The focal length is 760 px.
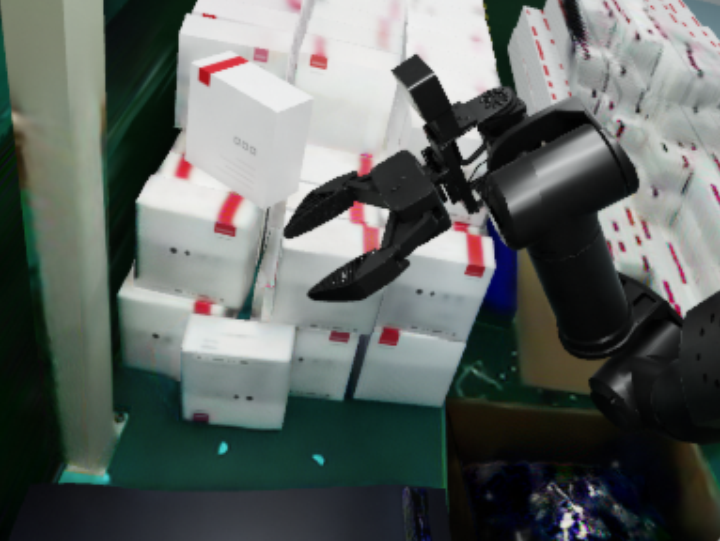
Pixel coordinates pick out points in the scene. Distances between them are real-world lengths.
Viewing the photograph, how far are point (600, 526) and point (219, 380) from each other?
0.785m

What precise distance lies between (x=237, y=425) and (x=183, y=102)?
41.9 cm

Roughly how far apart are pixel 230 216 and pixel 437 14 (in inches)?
20.19

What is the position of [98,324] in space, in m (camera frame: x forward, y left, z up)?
(0.807, 0.264, -0.054)

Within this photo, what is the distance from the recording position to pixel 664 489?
1489mm

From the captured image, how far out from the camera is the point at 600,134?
644 millimetres

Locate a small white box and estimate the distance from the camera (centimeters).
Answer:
(234, 367), 92.1 centimeters

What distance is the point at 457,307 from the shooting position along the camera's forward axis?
95.8 cm

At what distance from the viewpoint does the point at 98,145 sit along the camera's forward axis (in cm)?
68.3

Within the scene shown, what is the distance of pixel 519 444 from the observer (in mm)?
1474

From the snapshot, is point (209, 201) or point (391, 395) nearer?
point (209, 201)

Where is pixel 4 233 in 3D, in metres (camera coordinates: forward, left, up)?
(1.205, 0.532, 0.057)

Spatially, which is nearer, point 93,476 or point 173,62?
point 93,476

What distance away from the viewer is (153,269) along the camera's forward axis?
0.944 m

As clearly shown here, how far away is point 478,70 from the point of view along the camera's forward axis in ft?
3.391

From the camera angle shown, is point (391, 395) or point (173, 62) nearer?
point (391, 395)

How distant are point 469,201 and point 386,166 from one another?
0.090m

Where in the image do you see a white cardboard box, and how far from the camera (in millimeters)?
(249,158), 887 millimeters

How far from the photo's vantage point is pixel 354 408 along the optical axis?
3.456 ft
